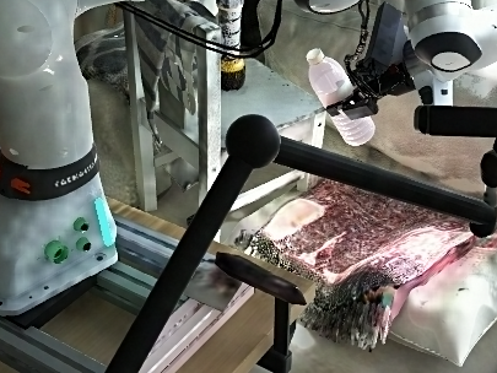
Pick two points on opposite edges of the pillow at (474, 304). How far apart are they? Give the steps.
True span: about 12.9 cm
Opposite edges: (438, 273), (495, 322)
Apparent span = sqrt((495 - 438)^2 + (322 - 273)^2) = 75 px
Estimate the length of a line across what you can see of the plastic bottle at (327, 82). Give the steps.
True span: about 6.1 cm
Opposite edges: (314, 90), (344, 72)
Apparent span = sqrt((344 - 314)^2 + (90 - 72)^2) = 35 px
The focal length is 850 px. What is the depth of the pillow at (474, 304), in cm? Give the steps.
Distance = focal length * true span / apparent span = 850 * 12.9 / 75 = 146.2 cm
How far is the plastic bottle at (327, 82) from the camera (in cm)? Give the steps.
Distance = focal length * true span / apparent span = 850 * 6.1 / 35 = 148.1 cm
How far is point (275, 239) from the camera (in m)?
1.586
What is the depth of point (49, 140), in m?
0.973
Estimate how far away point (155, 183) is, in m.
1.791
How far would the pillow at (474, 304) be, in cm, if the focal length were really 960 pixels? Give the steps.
Distance = focal length * true span / apparent span = 960 * 12.9 / 75 = 165.1 cm
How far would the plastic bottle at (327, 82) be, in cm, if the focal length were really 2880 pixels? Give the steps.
Distance = focal length * true span / apparent span = 2880 * 6.1 / 35 = 501.9 cm
